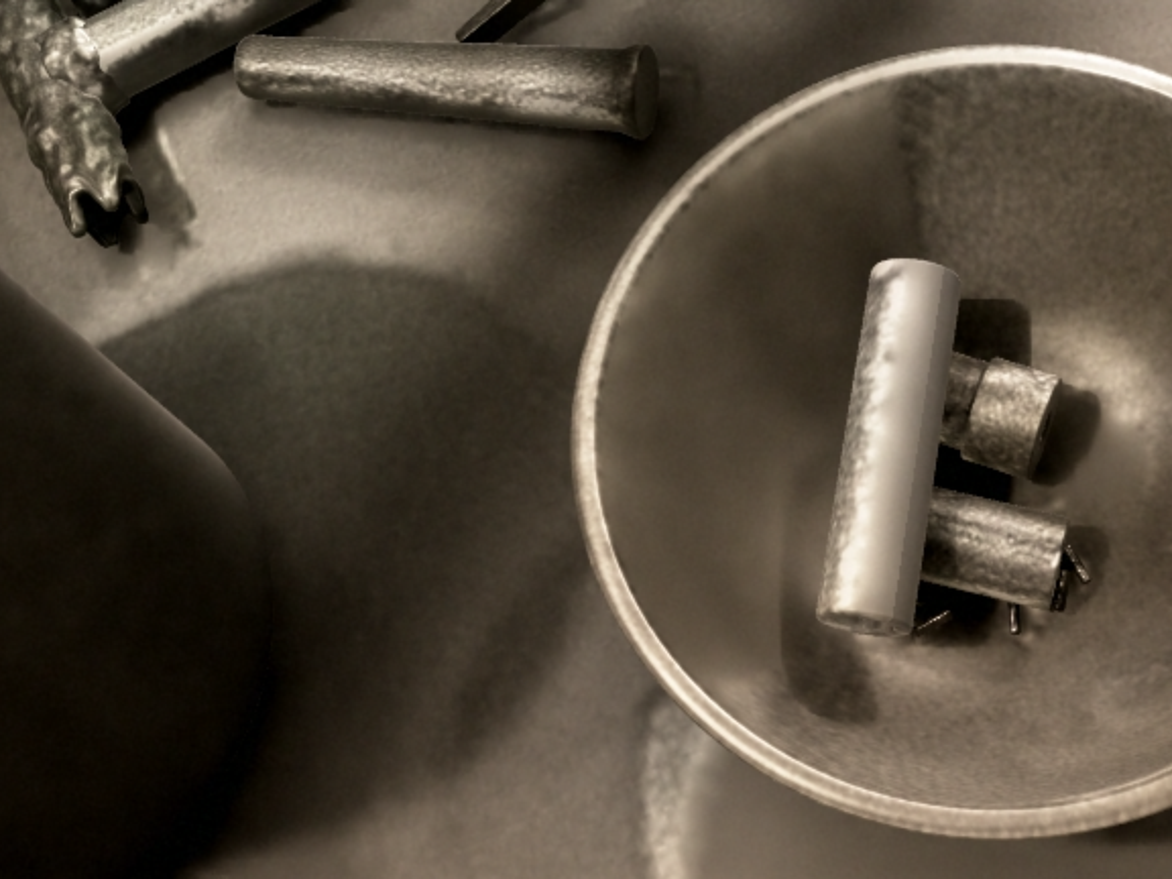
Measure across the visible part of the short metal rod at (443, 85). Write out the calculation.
Real size: about 13.4 cm
Endpoints: (236, 81), (659, 90)
Size in the image = sqrt((659 - 236)^2 + (90 - 81)^2) = 423 px
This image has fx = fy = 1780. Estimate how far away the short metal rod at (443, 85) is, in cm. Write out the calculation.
Distance = focal length * real size / size in the image = 1780 * 13.4 / 423 = 56.4 cm
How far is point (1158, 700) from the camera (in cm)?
43.9
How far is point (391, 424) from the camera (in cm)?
52.2
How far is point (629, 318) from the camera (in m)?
0.453
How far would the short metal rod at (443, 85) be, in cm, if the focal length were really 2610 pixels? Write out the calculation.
Distance = focal length * real size / size in the image = 2610 * 13.4 / 423 = 82.7 cm
